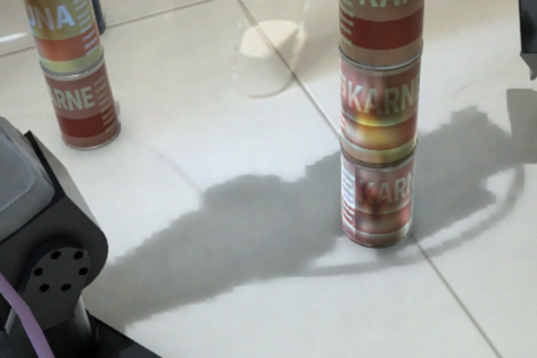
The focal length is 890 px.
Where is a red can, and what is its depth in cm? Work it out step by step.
Pixel: (379, 190)
Endpoints: (341, 198), (412, 196)
Apparent size = sqrt((412 - 341)^2 + (198 - 196)^2) = 71 px
True size ≈ 5.1 cm
Depth = focal length * true size / apparent size = 890 * 5.1 / 71 = 63.9 cm
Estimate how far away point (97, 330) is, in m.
0.59
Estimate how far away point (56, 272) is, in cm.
49.4
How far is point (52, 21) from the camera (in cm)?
68.6
